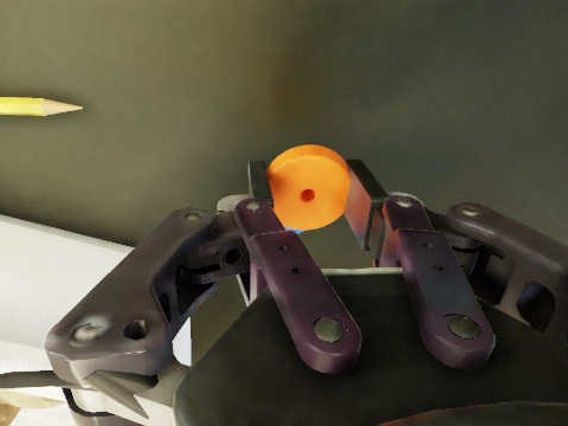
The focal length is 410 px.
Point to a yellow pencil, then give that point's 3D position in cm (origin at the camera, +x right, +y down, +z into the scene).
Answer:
(31, 107), at (-10.9, -4.6, 16.7)

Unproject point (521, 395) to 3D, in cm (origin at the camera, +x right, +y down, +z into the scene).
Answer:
(4.1, 3.2, 7.6)

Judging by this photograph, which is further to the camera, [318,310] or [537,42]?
[537,42]

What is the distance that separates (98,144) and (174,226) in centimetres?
10.2

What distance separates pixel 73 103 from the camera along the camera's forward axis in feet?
0.577

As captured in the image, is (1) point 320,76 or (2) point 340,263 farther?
(2) point 340,263

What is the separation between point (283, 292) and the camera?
3.38 inches

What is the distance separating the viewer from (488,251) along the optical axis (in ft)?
0.431

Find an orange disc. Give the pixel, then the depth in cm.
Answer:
(304, 201), 16.8 cm

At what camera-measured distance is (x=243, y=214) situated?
0.121 meters

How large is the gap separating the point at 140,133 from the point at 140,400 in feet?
0.458

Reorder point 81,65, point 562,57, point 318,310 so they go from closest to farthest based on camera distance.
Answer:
point 318,310
point 81,65
point 562,57

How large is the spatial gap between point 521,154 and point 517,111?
0.026 metres

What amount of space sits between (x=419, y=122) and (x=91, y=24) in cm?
15.1

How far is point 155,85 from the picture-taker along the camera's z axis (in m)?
0.176

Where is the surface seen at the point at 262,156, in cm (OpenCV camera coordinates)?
(-1.1, -2.8, 20.5)

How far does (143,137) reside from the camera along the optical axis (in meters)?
0.190

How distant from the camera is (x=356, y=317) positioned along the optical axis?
0.090 metres

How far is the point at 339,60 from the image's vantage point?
0.588 feet
